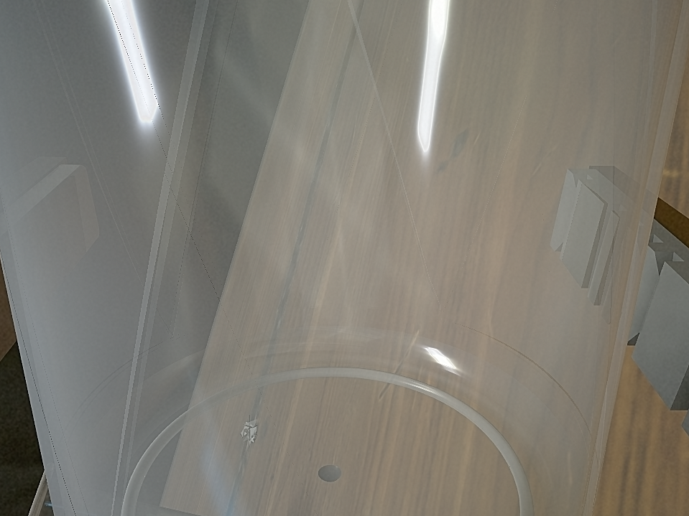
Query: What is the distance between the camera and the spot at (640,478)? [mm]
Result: It's roughly 131 mm from the lens.
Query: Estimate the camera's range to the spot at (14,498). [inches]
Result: Looks like 22.6 in.
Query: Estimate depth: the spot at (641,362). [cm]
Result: Its depth is about 5.9 cm.
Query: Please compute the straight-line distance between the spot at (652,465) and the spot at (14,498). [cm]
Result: Straight line: 63.5 cm.
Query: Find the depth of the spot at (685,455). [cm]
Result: 12.3 cm.
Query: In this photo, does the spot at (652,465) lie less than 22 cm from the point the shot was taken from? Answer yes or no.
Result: yes
